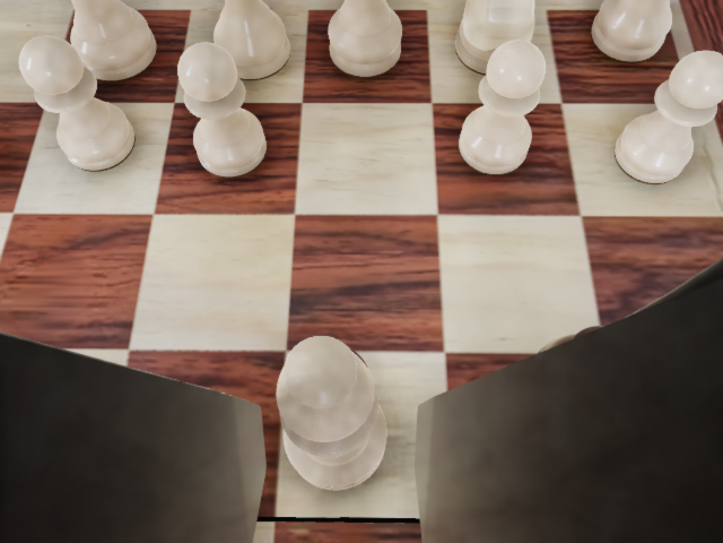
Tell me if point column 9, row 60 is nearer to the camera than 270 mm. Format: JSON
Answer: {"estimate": true}
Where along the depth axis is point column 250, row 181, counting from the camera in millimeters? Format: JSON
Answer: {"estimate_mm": 134}
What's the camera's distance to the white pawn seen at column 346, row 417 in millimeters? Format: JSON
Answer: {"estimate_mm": 74}
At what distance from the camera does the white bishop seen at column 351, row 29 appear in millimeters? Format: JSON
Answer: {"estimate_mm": 137}
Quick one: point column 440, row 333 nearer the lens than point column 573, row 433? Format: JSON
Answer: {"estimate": false}
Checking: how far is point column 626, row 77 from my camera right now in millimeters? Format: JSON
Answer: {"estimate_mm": 146}
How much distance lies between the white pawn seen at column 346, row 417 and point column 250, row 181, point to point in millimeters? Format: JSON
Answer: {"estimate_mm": 75}
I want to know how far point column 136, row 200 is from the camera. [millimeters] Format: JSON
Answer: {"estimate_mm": 132}
